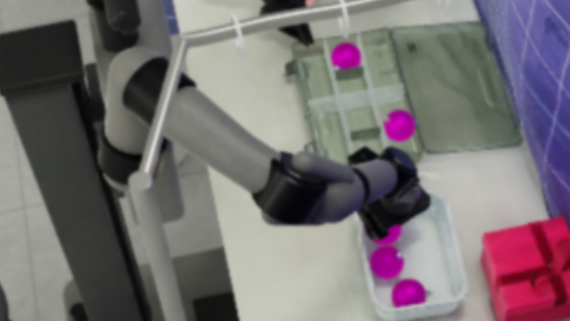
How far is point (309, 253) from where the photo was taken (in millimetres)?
2163

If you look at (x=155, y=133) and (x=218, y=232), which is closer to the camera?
(x=155, y=133)

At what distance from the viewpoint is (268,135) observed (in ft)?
7.577

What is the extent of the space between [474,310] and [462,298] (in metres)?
0.071

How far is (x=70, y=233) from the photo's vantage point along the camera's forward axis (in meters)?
2.147

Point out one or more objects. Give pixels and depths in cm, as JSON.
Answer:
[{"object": "red gift box", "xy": [535, 283], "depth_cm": 199.3}]

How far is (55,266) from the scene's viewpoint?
3.035 metres

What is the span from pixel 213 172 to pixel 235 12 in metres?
0.383

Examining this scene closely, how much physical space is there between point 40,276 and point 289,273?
107.2cm

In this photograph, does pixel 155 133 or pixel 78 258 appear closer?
pixel 155 133

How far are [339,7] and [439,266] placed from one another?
0.969m

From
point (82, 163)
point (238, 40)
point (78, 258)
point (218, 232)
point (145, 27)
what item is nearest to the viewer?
point (238, 40)

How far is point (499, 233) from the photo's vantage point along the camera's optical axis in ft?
6.771

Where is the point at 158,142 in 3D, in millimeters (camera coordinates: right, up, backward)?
(-119, 17, -1170)

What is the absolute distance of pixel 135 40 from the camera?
1.826 metres

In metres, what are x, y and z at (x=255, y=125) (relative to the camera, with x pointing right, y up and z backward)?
(-0.056, 0.065, -2.324)

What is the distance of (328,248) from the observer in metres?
2.167

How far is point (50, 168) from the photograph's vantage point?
1.982m
